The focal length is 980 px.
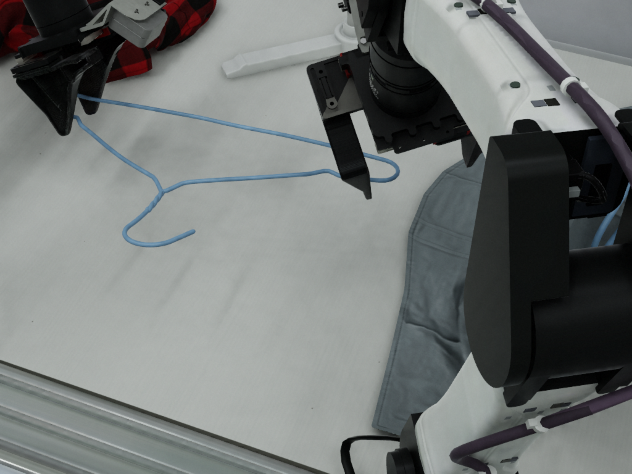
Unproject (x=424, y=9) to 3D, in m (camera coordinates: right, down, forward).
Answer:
(0.064, -0.134, 0.576)

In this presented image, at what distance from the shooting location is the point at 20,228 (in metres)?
1.044

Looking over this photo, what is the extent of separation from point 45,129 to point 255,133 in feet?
0.811

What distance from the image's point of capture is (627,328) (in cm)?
46.4

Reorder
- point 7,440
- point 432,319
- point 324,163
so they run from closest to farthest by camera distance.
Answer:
point 7,440 < point 432,319 < point 324,163

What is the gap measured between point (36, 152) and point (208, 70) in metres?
0.248

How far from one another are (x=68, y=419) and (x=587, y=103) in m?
0.596

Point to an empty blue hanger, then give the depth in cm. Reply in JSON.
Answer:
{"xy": [193, 181], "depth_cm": 92.9}

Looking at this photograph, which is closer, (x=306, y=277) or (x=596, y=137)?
(x=596, y=137)

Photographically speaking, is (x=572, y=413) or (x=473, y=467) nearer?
(x=572, y=413)

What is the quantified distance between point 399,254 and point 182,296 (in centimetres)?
23.0

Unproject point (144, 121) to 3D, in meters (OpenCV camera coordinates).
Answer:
(-0.205, -0.138, 1.173)

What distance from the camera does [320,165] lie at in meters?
1.127

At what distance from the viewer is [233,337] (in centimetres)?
95.1

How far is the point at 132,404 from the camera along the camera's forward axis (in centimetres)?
89.4

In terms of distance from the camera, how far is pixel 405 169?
1.127 meters

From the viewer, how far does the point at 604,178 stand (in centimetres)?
47.3

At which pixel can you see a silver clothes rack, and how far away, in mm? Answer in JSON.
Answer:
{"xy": [305, 51], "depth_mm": 1254}

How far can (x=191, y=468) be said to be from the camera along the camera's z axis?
0.853 m
